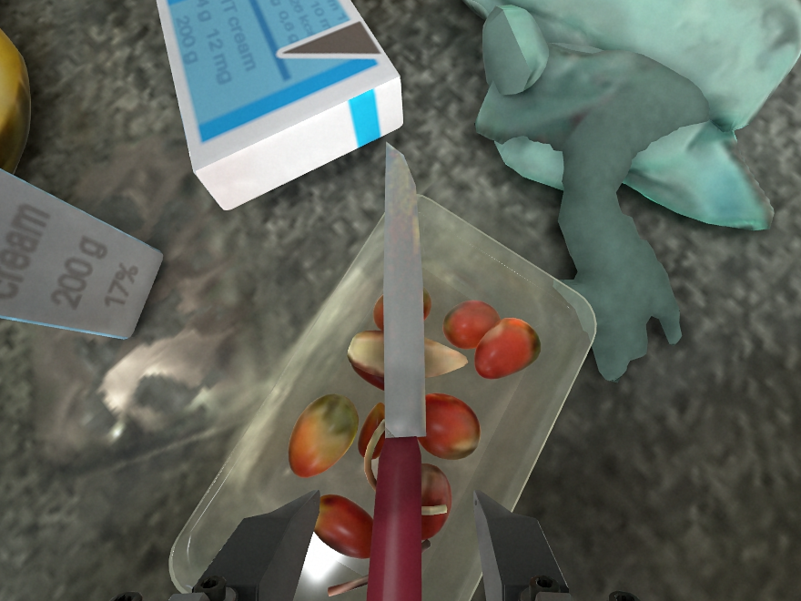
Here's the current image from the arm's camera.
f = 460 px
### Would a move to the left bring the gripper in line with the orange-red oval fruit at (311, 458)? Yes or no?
yes

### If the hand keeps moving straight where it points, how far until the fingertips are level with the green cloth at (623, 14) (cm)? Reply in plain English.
Approx. 3.2 cm.

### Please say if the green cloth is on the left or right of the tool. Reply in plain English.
From what I can see, right.

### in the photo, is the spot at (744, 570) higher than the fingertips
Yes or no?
No.

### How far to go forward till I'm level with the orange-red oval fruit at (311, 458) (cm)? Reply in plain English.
About 1.8 cm along the axis.

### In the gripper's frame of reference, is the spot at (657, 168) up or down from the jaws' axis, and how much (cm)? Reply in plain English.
It's 12.1 cm up in the gripper's frame.

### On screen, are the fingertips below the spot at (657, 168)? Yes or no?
Yes.

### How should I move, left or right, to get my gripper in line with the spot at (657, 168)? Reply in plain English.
The spot at (657, 168)? right.

